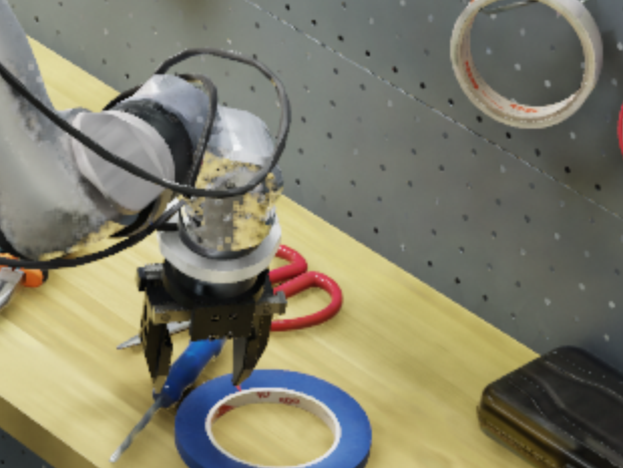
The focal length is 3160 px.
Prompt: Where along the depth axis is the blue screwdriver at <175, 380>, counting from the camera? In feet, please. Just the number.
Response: 6.4

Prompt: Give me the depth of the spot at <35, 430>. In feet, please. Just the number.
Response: 6.4

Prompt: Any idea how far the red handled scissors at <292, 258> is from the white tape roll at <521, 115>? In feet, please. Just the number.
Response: 0.8

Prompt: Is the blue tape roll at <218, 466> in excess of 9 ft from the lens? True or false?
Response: false

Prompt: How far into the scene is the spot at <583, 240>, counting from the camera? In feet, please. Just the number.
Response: 6.5

